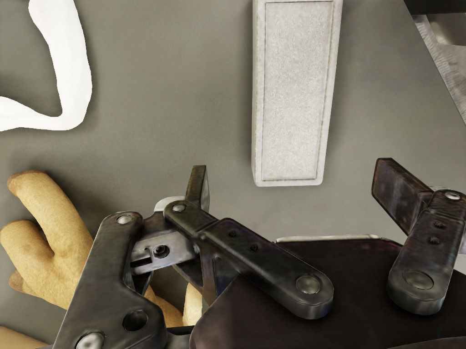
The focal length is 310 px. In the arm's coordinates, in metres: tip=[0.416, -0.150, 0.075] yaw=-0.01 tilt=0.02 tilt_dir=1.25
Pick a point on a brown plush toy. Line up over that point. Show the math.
Brown plush toy: at (63, 265)
Where the gripper would land: (274, 138)
Error right in the image ≈ -0.147 m
Error up in the image ≈ -0.071 m
Image right, in the arm's axes = (cos(yaw), sin(yaw)) = (cos(-0.01), sin(-0.01)) = (1.000, -0.010)
Image up, in the arm's axes = (-sin(yaw), cos(yaw)) = (0.010, 1.000)
Move = error right · image right + error up · image up = -0.147 · (1.000, -0.010) + (-0.071) · (0.010, 1.000) = (-0.148, -0.070) m
New position = tip + move = (0.416, -0.150) + (-0.148, -0.070) = (0.268, -0.220) m
Length of the move = √((-0.148)² + (-0.070)²) = 0.164 m
Already lined up (within 0.02 m)? 0.164 ≥ 0.02, so no
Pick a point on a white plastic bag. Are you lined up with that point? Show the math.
White plastic bag: at (68, 43)
Where the gripper would land: (274, 138)
Error right in the image ≈ -0.131 m
Error up in the image ≈ 0.065 m
Image right, in the arm's axes = (cos(yaw), sin(yaw)) = (cos(-0.01), sin(-0.01)) = (1.000, -0.010)
Image up, in the arm's axes = (-sin(yaw), cos(yaw)) = (0.010, 1.000)
Move = error right · image right + error up · image up = -0.131 · (1.000, -0.010) + 0.065 · (0.010, 1.000) = (-0.130, 0.066) m
New position = tip + move = (0.416, -0.150) + (-0.130, 0.066) = (0.286, -0.084) m
Length of the move = √((-0.130)² + 0.066²) = 0.146 m
Lined up (within 0.02 m)? 0.146 ≥ 0.02, so no
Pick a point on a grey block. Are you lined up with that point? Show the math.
Grey block: at (281, 88)
Where the gripper would land: (274, 138)
Error right in the image ≈ 0.004 m
Error up in the image ≈ 0.033 m
Image right, in the arm's axes = (cos(yaw), sin(yaw)) = (cos(-0.01), sin(-0.01)) = (1.000, -0.010)
Image up, in the arm's axes = (-sin(yaw), cos(yaw)) = (0.010, 1.000)
Move = error right · image right + error up · image up = 0.004 · (1.000, -0.010) + 0.033 · (0.010, 1.000) = (0.004, 0.033) m
New position = tip + move = (0.416, -0.150) + (0.004, 0.033) = (0.420, -0.117) m
Length of the move = √(0.004² + 0.033²) = 0.033 m
Lined up (within 0.02 m)? 0.033 ≥ 0.02, so no
